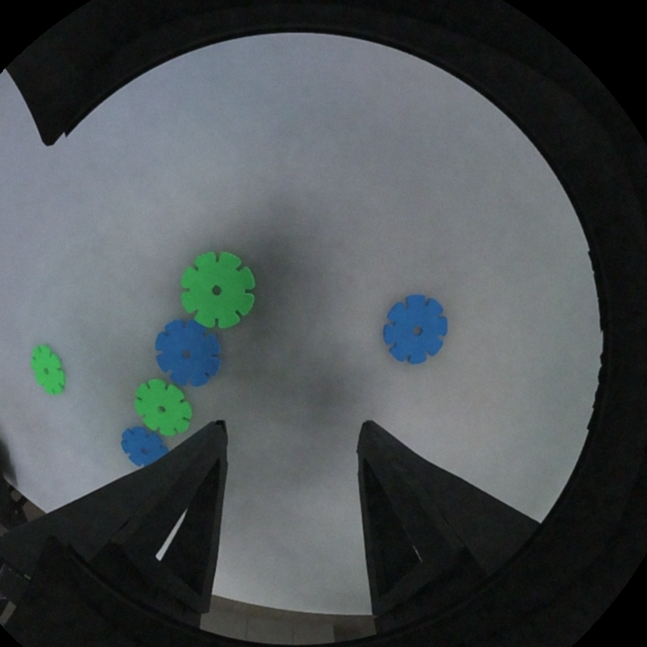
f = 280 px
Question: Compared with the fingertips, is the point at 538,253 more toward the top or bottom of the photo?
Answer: top

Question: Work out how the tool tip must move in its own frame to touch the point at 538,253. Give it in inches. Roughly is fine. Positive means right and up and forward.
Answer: (5, 3, 2)

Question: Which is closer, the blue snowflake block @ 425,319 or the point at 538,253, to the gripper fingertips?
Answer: blue snowflake block @ 425,319

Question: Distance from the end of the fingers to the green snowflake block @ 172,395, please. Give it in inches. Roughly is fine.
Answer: 3

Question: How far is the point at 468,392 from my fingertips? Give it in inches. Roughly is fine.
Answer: 4

